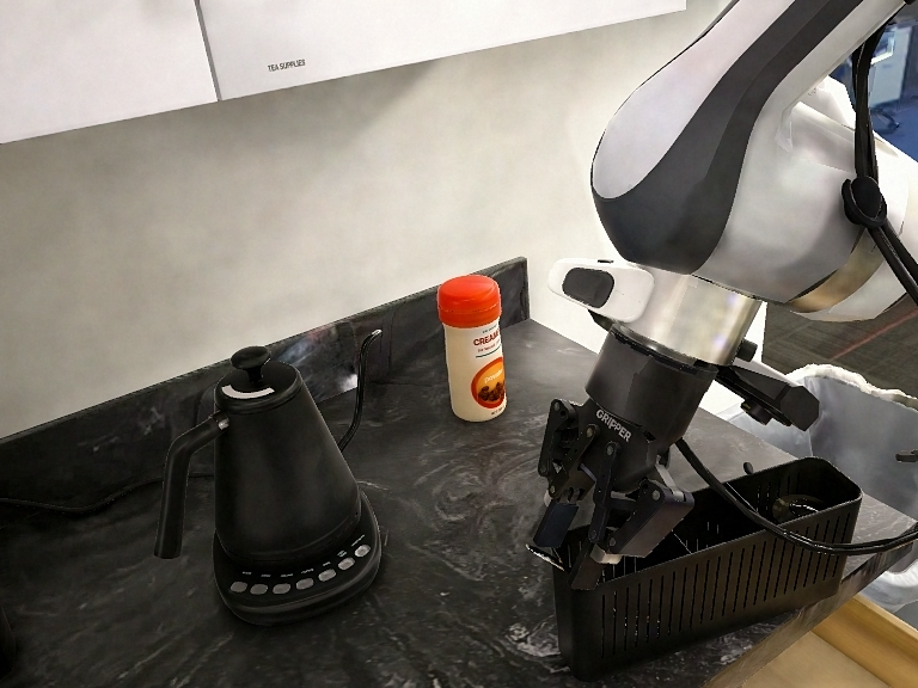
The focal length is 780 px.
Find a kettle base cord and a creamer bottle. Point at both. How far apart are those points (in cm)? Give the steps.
Kettle base cord: pixel (74, 511), depth ≈ 87.3 cm
Creamer bottle: pixel (464, 351), depth ≈ 92.1 cm
Gap across the image ≈ 47.2 cm
Depth gap = 92.1 - 87.3 = 4.8 cm
Total distance = √(gap across the image² + depth gap²) = √(47.2² + 4.8²) = 47.4 cm
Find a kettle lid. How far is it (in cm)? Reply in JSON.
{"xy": [246, 393], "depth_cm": 69.1}
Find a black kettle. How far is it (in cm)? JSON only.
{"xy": [292, 450], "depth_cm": 70.1}
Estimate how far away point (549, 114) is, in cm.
110.8
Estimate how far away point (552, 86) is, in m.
1.09
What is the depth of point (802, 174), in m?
0.35
